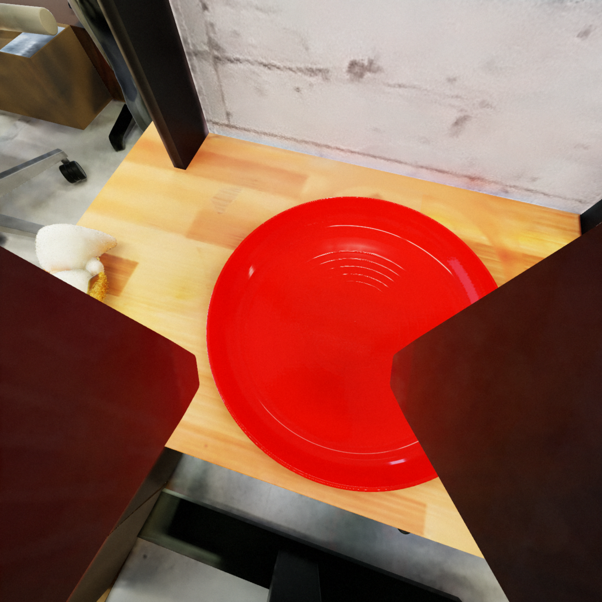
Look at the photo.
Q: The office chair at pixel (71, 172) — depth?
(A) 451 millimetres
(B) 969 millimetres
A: B
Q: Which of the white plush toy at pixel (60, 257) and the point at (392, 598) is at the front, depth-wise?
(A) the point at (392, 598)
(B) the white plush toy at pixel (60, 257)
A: B
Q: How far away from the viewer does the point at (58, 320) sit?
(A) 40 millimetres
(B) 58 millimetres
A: A
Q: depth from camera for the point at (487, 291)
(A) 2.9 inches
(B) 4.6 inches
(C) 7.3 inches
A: C
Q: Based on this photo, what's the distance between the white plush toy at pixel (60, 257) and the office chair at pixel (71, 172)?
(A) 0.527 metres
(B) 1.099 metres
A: B
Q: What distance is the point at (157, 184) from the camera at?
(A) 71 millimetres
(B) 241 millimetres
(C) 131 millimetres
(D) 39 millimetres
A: B
